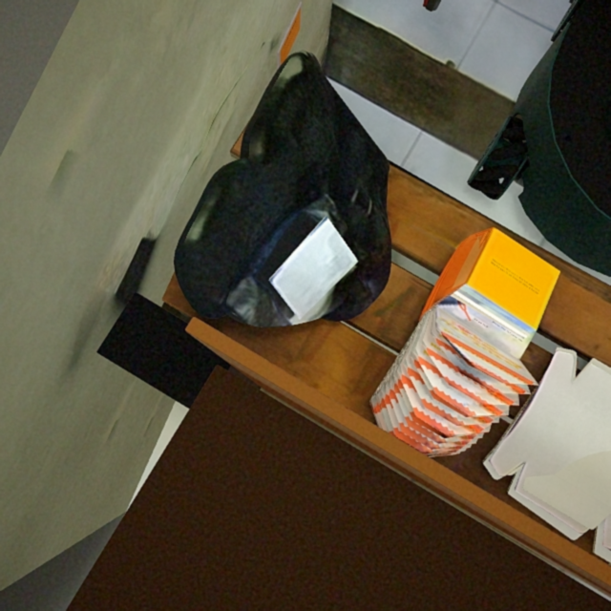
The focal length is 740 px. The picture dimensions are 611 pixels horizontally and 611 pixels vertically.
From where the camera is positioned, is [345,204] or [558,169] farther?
[558,169]

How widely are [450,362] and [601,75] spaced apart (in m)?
0.650

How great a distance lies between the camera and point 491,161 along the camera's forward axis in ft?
4.171

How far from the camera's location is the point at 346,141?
840mm

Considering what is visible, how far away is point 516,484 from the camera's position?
33.32 inches

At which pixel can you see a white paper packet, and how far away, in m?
(309, 279), 0.780 m

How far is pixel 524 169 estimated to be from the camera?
4.150 feet

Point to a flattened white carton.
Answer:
[584, 418]

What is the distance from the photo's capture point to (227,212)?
2.449 feet

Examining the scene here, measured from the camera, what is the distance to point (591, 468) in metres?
0.849

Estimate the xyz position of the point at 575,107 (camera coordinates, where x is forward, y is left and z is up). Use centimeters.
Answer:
(110.9, -40.7, 29.9)

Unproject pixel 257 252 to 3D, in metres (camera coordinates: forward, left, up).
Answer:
(0.766, 0.050, 0.055)

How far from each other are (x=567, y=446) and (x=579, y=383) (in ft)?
0.245

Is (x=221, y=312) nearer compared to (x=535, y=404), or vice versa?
(x=221, y=312)

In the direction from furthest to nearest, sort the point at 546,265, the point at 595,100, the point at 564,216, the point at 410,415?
the point at 564,216
the point at 595,100
the point at 546,265
the point at 410,415

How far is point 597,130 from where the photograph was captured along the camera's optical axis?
1105 mm

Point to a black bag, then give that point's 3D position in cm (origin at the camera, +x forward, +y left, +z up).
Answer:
(247,242), at (76.4, 6.0, 6.6)

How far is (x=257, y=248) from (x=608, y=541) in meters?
0.520

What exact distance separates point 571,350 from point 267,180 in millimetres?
411

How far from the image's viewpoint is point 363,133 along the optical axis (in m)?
0.870
